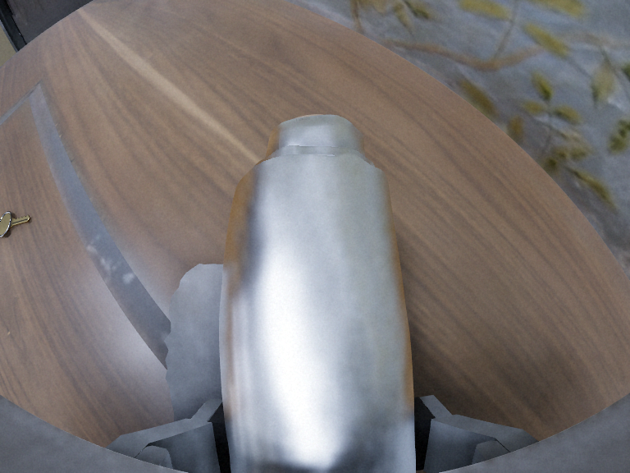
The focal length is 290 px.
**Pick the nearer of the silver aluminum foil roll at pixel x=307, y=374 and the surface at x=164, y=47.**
Comparing the silver aluminum foil roll at pixel x=307, y=374 and the surface at x=164, y=47, the smaller distance from the camera belongs to the silver aluminum foil roll at pixel x=307, y=374.

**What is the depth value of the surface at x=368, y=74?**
The surface at x=368, y=74 appears at a camera distance of 202 mm.

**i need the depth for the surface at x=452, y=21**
The surface at x=452, y=21 sits 150 mm from the camera.

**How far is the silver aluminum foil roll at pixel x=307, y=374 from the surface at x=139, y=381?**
The distance of the silver aluminum foil roll at pixel x=307, y=374 from the surface at x=139, y=381 is about 110 mm.

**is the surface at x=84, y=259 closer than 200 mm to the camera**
yes

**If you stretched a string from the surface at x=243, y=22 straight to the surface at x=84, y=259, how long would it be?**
The surface at x=84, y=259 lies at a distance from the surface at x=243, y=22 of about 244 mm.

